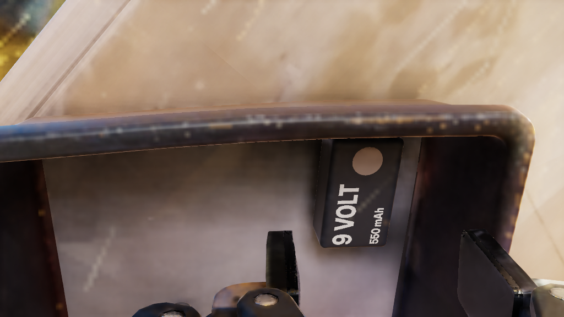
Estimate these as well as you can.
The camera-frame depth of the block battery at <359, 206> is 21.6 cm.
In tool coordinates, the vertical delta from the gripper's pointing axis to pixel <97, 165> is 1.5 cm up.
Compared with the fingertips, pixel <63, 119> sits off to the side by 9.7 cm left.
